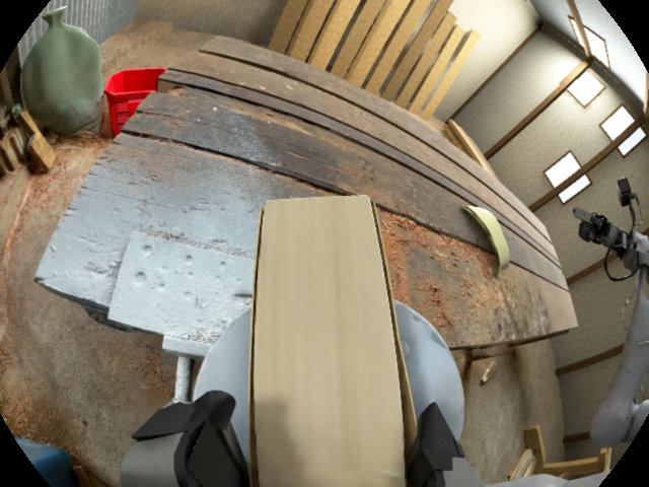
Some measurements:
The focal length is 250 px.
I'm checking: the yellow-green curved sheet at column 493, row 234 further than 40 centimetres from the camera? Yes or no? Yes
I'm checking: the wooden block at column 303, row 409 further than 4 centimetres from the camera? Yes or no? Yes
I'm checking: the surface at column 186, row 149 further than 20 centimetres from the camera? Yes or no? Yes
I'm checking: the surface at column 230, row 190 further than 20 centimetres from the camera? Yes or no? Yes
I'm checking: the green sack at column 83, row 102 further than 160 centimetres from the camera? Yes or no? No
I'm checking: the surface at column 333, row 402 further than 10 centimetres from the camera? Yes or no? No
